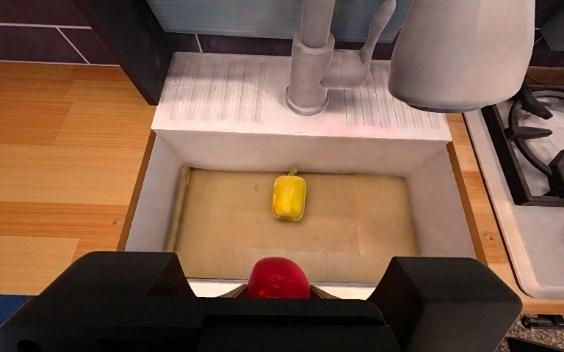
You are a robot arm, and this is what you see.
The maximum extent of the yellow bell pepper near (289, 185) is roughly 6 centimeters.
The yellow bell pepper near (289, 185) measures 4 centimeters across.
Of the yellow bell pepper near (289, 185) and the tap lever, the more distant from the viewpoint is the yellow bell pepper.
